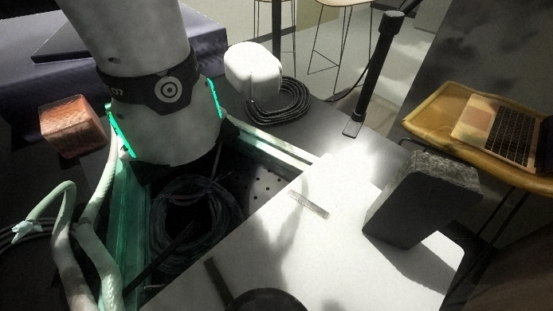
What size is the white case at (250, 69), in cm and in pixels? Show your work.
Real size ≈ 15.6 cm
Edges: (228, 47), (276, 95)
Apparent size = √((276 - 228)² + (95 - 47)²) = 68 px
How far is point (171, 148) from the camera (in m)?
0.327
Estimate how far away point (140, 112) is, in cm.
28.7
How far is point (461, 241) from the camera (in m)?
1.228
